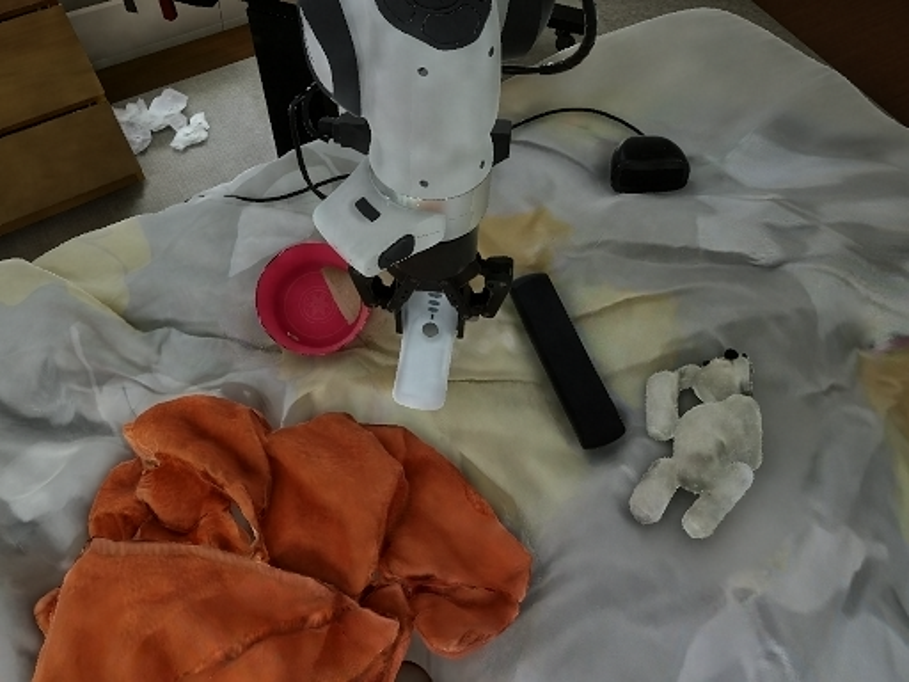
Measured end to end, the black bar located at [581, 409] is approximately 8 in.
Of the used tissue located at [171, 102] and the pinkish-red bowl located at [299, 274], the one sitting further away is the used tissue.
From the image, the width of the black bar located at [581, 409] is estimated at 2 in.
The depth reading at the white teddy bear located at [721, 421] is 30 in.
